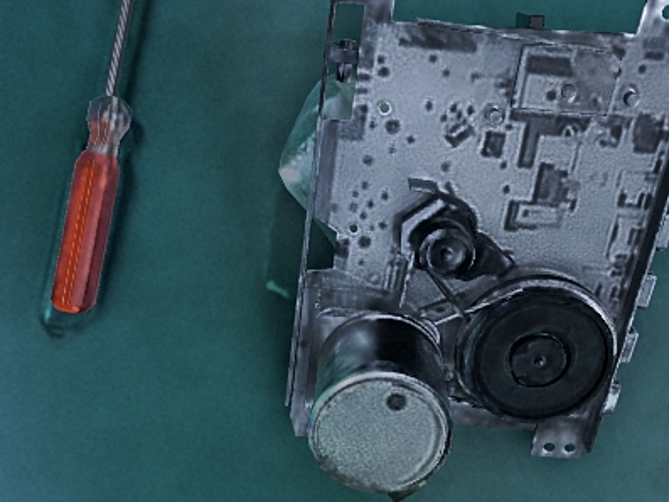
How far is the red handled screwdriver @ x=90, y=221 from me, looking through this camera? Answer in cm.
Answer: About 18.3cm from the camera.
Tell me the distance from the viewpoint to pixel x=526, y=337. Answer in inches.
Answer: Approximately 6.5in.
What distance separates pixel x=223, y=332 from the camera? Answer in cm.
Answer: Roughly 19.5cm from the viewpoint.
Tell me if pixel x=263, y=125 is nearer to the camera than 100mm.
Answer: no
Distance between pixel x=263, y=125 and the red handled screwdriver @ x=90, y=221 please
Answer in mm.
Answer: Roughly 52mm.
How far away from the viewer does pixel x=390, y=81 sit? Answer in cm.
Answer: That's 15.1cm.
